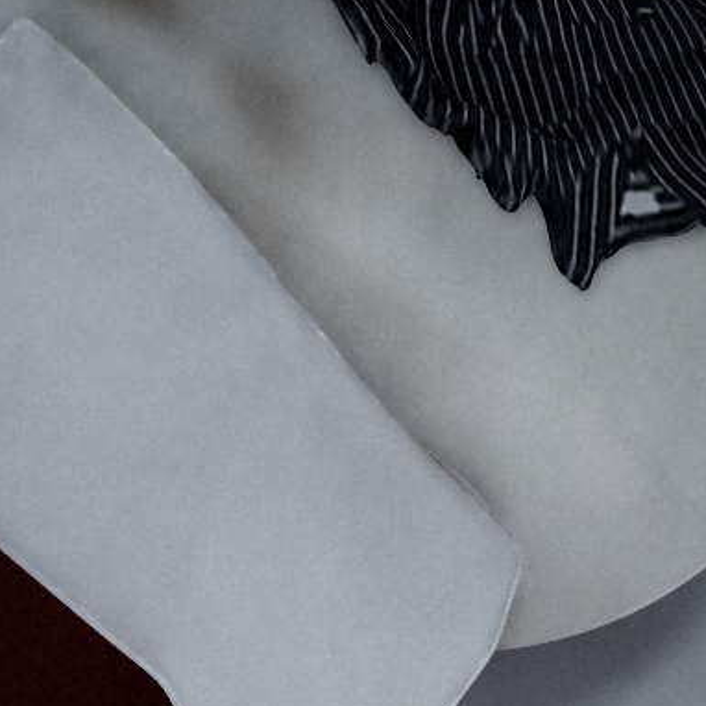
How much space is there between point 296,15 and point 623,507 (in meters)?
0.472

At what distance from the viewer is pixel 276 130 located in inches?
18.90

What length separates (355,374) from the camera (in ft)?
1.315

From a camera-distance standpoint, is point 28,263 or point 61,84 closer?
point 28,263

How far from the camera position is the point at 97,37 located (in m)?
0.454

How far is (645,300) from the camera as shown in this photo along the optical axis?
54.4 centimetres

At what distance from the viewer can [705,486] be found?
527 millimetres

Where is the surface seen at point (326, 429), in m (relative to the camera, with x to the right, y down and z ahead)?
(-0.018, 0.049, 0.389)

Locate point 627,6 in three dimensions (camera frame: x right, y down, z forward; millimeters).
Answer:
(242, -307, 580)

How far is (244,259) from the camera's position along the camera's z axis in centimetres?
39.1

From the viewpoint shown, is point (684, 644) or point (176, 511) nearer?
point (176, 511)

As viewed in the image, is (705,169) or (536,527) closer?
(536,527)

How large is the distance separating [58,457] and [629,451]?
429 mm

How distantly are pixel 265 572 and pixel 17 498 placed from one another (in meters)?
0.149

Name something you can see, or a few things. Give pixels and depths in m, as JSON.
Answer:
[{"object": "black pinstriped shirt", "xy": [616, 19], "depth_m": 0.574}, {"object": "folded white cloth", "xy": [135, 459], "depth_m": 0.354}]

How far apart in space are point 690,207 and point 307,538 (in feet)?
1.444

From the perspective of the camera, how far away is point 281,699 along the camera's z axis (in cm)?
35.2

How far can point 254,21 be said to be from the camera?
0.491 metres
